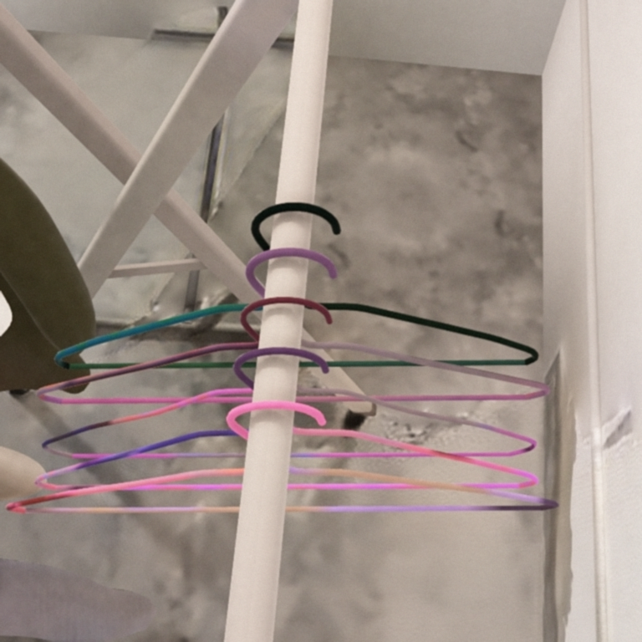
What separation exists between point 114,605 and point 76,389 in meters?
0.353

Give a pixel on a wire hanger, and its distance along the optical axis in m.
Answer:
(389, 441), 0.532 m

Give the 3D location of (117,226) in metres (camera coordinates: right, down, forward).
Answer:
(-0.264, -0.122, 1.088)

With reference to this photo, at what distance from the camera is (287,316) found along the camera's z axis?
0.423 metres

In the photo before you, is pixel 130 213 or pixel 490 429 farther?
pixel 130 213

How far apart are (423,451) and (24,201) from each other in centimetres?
44.1

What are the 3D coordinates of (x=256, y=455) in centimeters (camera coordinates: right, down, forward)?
(-3.0, 6.3, 39.2)

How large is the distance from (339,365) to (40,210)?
349 millimetres

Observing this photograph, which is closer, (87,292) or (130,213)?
(87,292)

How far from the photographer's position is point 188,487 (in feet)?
2.054

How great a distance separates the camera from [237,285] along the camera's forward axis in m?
1.330

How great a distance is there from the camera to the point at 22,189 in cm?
75.8

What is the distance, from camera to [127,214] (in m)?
1.056

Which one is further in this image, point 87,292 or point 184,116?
point 87,292

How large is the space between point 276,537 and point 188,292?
1.563 metres

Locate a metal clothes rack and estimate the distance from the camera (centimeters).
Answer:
[228,74], 79.3 centimeters

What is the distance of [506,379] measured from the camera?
583mm

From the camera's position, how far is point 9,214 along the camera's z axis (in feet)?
2.453

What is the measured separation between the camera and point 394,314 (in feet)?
1.827
